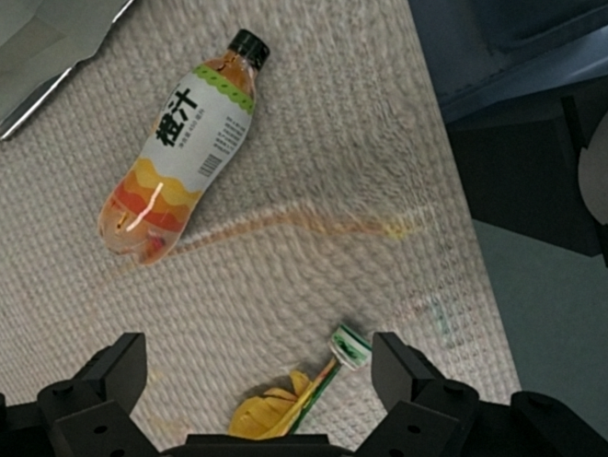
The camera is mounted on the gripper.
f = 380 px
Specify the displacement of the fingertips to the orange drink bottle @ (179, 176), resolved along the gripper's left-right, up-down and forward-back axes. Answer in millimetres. Left by 63 mm / up by 69 mm / forward by 164 mm
